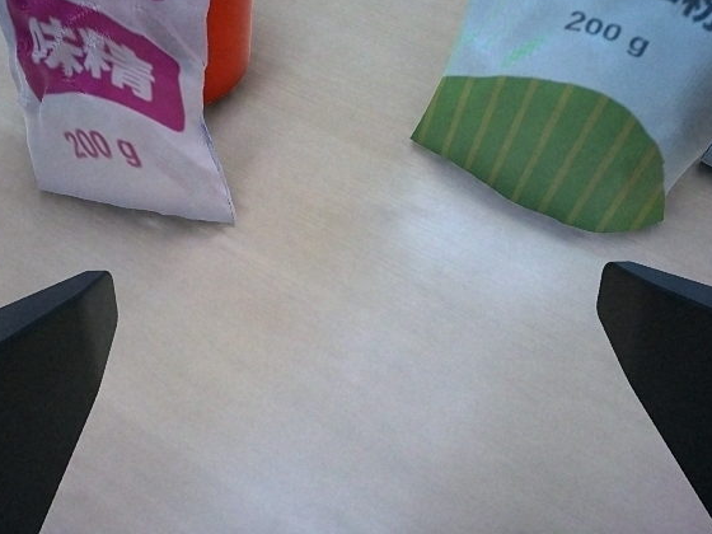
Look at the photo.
Input: Point (24, 155), relative to the gripper: left side or right side?
Output: left
Input: how to center the jaws on point (425, 14)? left or right, up or down, how much
(Unit: millimeters)
Output: 73 to the right, 28 up
Input: In gripper coordinates, how is point (473, 71) offset from the fingertips? (Unit: millimeters)
Output: 71 to the right, 10 up, 203 forward
